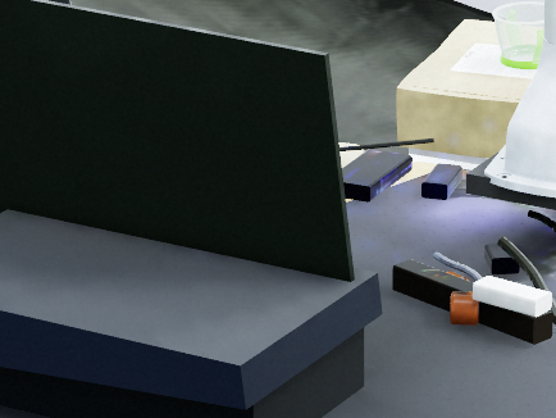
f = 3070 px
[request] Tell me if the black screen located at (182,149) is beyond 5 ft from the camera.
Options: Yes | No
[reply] Yes
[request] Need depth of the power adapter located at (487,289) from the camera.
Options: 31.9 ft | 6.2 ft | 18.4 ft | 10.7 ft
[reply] 10.7 ft
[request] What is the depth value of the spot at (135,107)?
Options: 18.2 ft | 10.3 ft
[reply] 10.3 ft
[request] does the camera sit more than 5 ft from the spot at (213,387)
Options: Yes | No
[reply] Yes
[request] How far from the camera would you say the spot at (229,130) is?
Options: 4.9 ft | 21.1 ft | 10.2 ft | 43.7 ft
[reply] 10.2 ft
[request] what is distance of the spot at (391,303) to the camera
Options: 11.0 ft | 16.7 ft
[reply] 11.0 ft
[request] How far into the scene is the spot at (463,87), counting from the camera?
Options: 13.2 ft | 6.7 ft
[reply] 13.2 ft
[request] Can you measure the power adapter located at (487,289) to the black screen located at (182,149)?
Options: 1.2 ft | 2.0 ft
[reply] 1.2 ft
